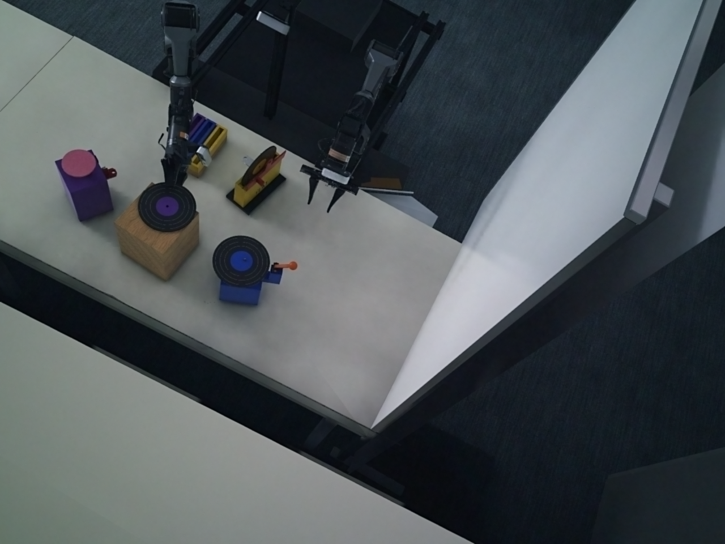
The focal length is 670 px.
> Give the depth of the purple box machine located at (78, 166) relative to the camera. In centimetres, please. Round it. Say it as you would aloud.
One hundred seventy-seven centimetres.
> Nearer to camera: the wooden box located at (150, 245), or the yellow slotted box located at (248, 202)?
The wooden box.
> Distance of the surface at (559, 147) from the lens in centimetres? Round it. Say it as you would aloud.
One hundred forty-three centimetres.
